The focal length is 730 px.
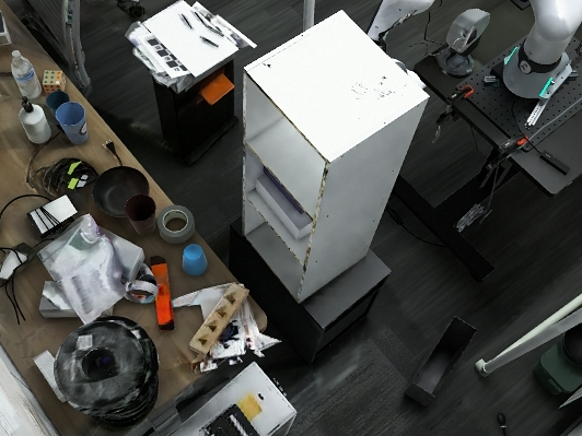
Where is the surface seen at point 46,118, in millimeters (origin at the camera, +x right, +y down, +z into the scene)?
(-797, -325, 2374)

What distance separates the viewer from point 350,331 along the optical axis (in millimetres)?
2867

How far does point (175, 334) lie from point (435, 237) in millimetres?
1389

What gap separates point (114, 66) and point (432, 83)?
165.3cm

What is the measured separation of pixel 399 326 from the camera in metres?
2.891

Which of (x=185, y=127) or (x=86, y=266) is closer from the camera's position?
(x=86, y=266)

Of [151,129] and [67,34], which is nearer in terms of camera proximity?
[67,34]

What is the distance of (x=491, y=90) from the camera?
2.307 meters

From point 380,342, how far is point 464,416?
414 mm

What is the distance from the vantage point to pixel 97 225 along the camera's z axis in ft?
7.274

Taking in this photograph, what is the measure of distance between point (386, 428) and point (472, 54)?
4.503 ft

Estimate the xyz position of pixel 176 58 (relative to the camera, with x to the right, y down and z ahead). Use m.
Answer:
(-0.408, -0.570, 2.613)

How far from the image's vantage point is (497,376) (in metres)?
2.827

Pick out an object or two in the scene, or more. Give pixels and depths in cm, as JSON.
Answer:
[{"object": "night stand", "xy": [332, 299], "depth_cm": 240.6}, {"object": "filament spool", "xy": [65, 366], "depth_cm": 161.3}, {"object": "white shelf", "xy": [362, 101], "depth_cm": 165.7}, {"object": "black open container", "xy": [438, 358], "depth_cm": 283.8}]

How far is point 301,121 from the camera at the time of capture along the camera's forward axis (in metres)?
1.623

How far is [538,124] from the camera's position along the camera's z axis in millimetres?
2259

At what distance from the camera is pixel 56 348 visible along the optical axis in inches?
80.38

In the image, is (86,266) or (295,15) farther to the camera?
(295,15)
